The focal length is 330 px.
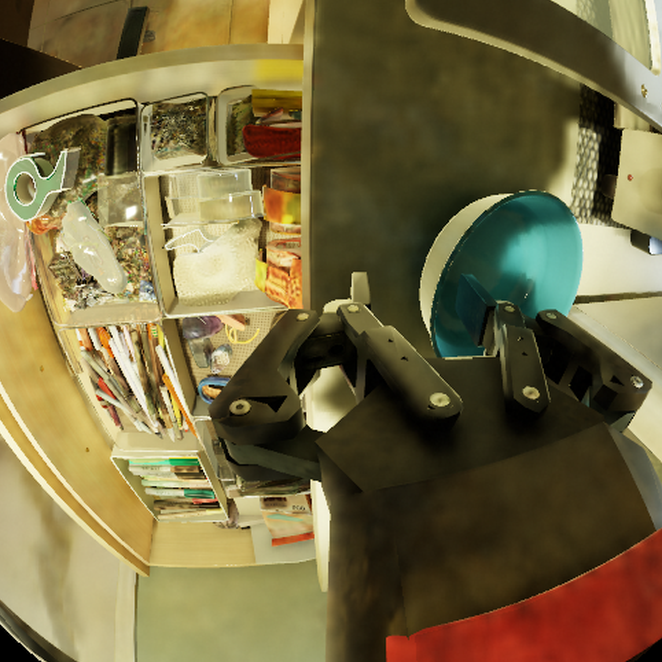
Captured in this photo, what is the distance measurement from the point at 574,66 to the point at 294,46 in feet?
0.557

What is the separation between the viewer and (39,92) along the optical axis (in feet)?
0.385

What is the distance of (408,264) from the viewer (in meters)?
0.178

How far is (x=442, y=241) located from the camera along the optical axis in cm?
14.9

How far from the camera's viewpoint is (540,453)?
0.132 feet

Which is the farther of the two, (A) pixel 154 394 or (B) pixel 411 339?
(A) pixel 154 394

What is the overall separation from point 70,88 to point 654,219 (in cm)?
40.2

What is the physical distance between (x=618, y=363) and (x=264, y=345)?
0.122m

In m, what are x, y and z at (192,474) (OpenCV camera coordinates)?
(-0.226, 0.242, 0.472)

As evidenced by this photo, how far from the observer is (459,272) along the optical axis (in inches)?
7.22

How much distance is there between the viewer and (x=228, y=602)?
48.0 centimetres

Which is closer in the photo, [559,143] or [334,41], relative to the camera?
[334,41]

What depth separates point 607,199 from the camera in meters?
0.187

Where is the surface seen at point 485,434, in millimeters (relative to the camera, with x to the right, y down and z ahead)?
(37, 26, 70)

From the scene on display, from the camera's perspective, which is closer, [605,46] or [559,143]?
[605,46]

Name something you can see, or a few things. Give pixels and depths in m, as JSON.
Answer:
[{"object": "plastic bag", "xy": [2, 267], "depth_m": 0.208}]

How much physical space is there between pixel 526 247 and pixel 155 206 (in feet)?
1.104

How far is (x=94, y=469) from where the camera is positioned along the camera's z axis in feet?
1.298
